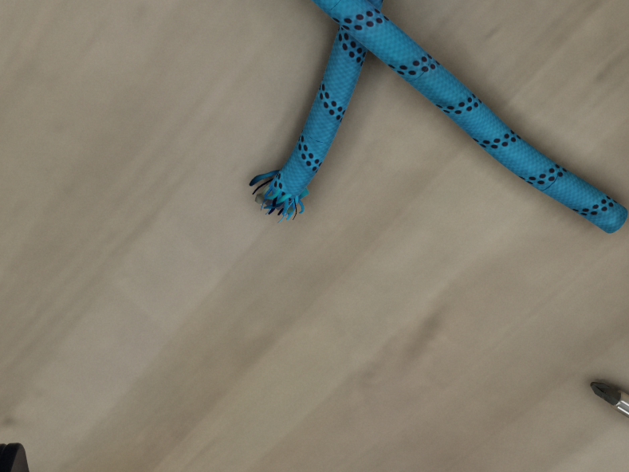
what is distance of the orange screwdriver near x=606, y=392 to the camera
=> 17.9 in.
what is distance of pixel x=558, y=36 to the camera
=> 13.6 in.
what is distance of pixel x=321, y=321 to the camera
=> 17.4 in.
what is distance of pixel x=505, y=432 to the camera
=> 19.1 in.
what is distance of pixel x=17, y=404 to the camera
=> 19.3 in.
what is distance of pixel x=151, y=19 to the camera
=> 13.7 in.
